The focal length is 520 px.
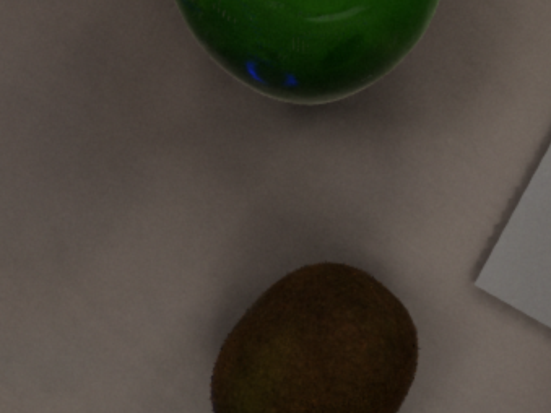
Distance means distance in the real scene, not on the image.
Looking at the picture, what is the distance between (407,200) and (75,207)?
0.124 m

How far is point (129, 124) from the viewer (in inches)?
7.90

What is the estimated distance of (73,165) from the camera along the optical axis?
0.656ft

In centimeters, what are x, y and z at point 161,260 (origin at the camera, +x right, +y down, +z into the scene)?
(-4.2, 2.1, 19.7)

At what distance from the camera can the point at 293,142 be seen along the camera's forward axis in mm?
199

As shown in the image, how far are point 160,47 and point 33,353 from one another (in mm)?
123

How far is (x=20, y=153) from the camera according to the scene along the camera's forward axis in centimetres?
20.1

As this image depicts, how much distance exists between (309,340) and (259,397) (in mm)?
22

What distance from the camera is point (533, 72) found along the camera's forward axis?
0.199 metres

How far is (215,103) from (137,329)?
90mm

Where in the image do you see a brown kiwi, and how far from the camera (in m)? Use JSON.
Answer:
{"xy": [273, 376], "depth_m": 0.143}

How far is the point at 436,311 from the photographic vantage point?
19.3 cm

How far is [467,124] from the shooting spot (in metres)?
0.198

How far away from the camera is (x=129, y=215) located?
0.198 metres

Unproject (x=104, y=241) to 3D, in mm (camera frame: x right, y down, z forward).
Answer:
(-63, 14, 198)
